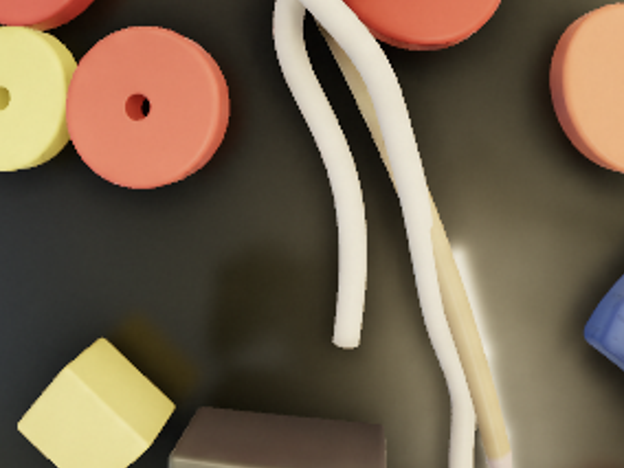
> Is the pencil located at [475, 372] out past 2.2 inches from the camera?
yes
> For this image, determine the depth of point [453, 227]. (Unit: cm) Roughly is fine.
approximately 13 centimeters
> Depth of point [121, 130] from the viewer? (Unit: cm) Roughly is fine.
approximately 12 centimeters
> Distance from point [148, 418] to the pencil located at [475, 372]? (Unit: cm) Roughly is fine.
approximately 8 centimeters
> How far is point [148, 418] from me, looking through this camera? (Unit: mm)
approximately 126 millimeters
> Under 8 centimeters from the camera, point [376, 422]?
no
